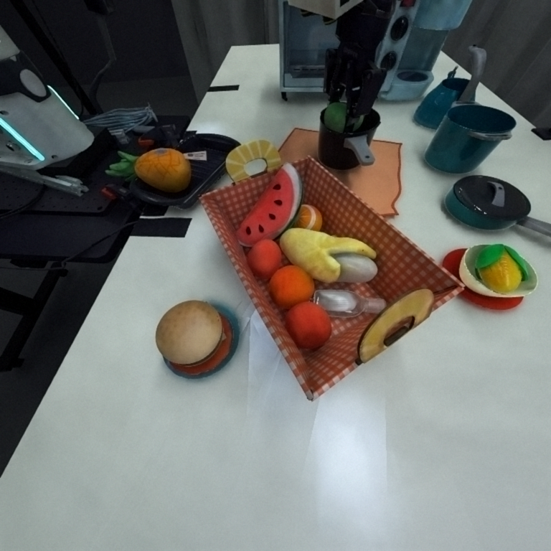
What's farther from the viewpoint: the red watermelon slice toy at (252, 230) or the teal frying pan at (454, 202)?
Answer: The teal frying pan.
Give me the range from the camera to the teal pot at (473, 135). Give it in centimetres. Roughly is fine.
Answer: Roughly 35 cm.
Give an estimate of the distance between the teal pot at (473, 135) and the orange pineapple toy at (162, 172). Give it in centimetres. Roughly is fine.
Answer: Roughly 56 cm.
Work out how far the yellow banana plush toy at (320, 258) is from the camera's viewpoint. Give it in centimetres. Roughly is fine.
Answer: Roughly 24 cm.
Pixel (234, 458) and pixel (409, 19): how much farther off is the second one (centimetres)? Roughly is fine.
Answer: Roughly 25 cm.
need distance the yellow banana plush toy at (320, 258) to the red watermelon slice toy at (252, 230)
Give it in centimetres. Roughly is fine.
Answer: Roughly 11 cm.
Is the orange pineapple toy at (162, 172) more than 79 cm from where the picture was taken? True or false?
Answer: False.
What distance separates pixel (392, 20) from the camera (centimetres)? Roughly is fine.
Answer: Roughly 46 cm.
